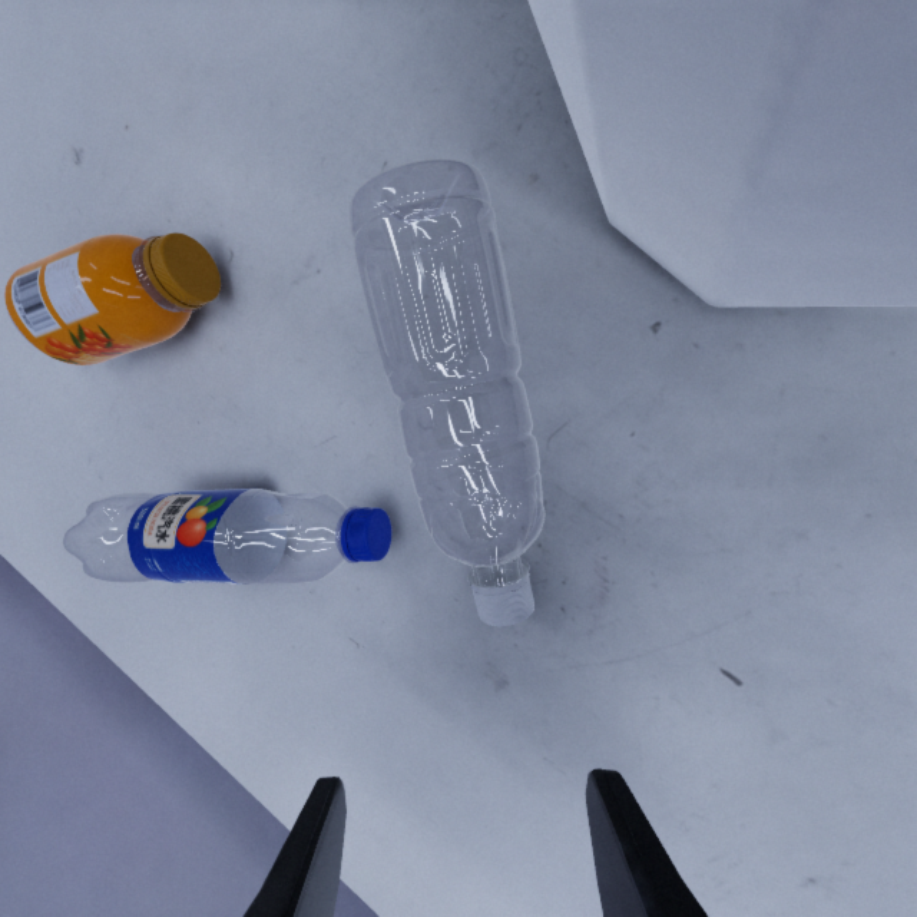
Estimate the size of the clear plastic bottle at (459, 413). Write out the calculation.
Actual size ≈ 19.1 cm
Opposite edges: (411, 162), (494, 594)
Size in the image = √((494 - 411)² + (594 - 162)²) = 440 px
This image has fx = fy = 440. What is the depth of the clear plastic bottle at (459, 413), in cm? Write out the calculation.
Distance = focal length × actual size / size in the image = 440 × 19.1 / 440 = 19.1 cm
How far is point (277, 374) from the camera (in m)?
0.287
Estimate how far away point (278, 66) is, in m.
0.246
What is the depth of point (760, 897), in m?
0.252
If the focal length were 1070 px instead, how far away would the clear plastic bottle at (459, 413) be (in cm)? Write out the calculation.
Distance = focal length × actual size / size in the image = 1070 × 19.1 / 440 = 46.4 cm
